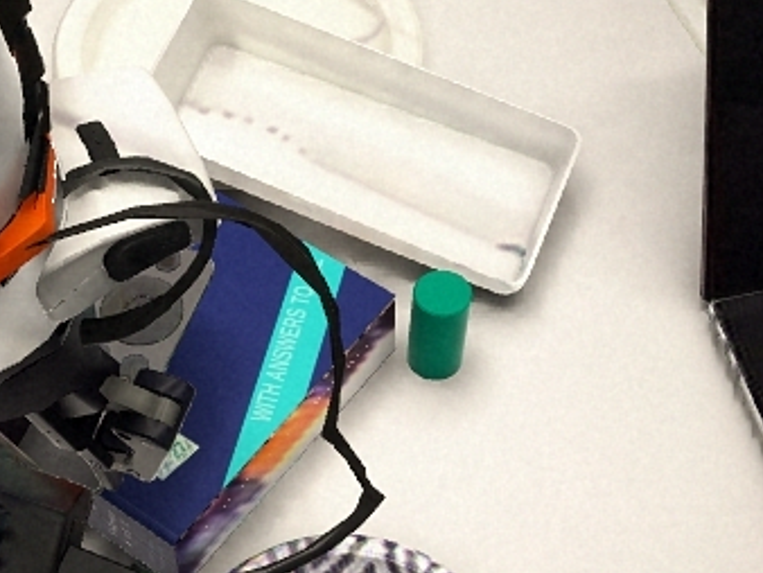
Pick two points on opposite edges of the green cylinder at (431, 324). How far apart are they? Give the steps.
Physical size ≈ 2.9 cm
Edges: (408, 322), (467, 328)
Size in pixels = √((467 − 408)² + (328 − 322)²) = 59 px
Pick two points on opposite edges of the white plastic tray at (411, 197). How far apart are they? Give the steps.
Physical size ≈ 23.6 cm
Edges: (156, 59), (552, 217)
Size in pixels = √((552 − 156)² + (217 − 59)²) = 426 px
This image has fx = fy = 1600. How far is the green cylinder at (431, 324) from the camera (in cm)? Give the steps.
Distance = focal length × physical size / size in pixels = 1600 × 2.9 / 59 = 78.6 cm
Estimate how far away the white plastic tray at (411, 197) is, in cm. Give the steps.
Distance = focal length × physical size / size in pixels = 1600 × 23.6 / 426 = 88.6 cm
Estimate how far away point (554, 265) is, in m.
0.872
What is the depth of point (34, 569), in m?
0.494
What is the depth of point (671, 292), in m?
0.857
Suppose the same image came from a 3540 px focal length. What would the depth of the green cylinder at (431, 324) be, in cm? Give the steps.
Distance = focal length × physical size / size in pixels = 3540 × 2.9 / 59 = 174.0 cm
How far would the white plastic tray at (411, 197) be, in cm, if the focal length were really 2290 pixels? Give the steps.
Distance = focal length × physical size / size in pixels = 2290 × 23.6 / 426 = 126.9 cm
